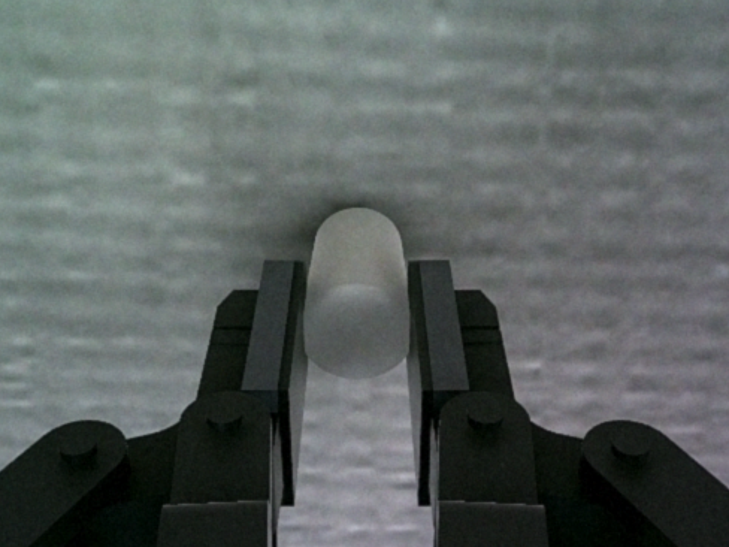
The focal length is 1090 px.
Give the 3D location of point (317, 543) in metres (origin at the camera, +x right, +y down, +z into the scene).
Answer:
(-0.011, 0.062, 0.253)

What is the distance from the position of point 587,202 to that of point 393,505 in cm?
8.6

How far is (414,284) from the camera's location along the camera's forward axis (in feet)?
0.569

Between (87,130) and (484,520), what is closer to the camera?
(484,520)

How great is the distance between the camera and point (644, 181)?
202mm

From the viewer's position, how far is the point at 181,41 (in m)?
0.187

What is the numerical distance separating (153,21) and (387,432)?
10.0 centimetres

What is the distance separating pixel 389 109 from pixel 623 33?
4.3 centimetres

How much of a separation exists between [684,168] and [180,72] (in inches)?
3.67

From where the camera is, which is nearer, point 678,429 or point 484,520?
point 484,520

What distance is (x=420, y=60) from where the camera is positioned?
0.621 ft

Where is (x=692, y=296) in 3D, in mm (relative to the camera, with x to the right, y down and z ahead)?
(65, 5, 216)

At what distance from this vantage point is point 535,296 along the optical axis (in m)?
0.216

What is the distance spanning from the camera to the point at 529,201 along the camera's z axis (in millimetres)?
204

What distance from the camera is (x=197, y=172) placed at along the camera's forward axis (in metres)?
0.201

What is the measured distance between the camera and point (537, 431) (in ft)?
0.492

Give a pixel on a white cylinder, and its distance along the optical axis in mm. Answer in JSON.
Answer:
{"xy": [368, 328], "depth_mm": 180}

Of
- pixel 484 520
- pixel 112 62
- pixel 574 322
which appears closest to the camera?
pixel 484 520
